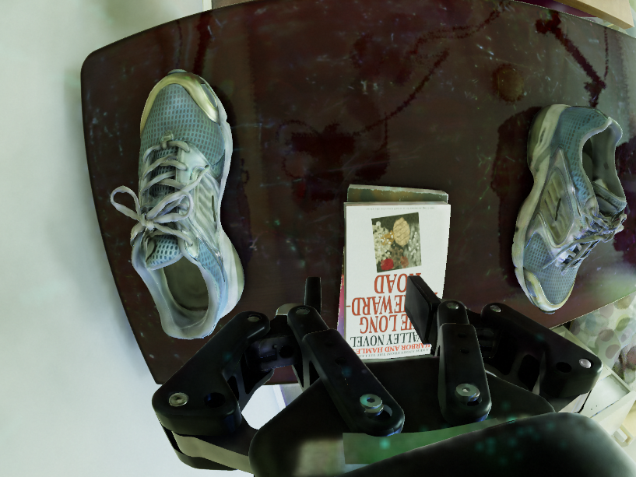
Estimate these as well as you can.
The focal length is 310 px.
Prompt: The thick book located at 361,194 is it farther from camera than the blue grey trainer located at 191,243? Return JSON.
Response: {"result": true}

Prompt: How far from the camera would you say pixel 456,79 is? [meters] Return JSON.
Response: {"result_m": 0.293}

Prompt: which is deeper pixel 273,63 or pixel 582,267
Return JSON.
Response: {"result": "pixel 582,267"}

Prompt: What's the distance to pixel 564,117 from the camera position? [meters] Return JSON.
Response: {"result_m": 0.250}

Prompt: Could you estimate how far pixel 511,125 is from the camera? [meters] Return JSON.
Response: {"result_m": 0.306}

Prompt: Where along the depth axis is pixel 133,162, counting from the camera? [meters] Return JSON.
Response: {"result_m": 0.315}

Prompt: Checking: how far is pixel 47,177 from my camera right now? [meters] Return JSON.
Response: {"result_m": 0.277}

